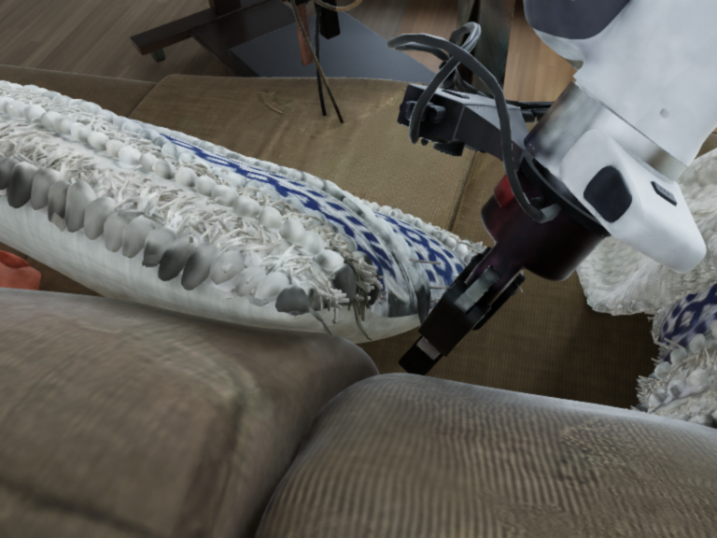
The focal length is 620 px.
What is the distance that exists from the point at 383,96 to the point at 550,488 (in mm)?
835

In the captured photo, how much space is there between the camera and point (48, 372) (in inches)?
9.78

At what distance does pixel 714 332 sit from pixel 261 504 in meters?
0.409

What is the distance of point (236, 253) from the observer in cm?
30.9

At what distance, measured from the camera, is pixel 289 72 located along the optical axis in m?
1.529

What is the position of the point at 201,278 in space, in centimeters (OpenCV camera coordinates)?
(-7.7, 0.5, 31.0)

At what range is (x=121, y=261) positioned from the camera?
343mm

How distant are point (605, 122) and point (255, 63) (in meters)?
1.351

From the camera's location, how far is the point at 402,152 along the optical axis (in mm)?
900

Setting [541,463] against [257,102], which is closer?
[541,463]

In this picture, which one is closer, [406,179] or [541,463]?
[541,463]

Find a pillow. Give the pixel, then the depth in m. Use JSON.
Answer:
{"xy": [347, 270], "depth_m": 0.343}

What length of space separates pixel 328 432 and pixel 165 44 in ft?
5.917

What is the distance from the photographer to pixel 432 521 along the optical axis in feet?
0.715

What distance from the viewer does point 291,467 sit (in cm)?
26.8

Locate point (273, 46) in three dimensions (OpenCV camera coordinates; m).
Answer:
(-0.217, -0.570, 1.609)

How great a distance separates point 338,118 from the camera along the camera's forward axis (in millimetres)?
954

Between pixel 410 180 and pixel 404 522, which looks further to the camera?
pixel 410 180
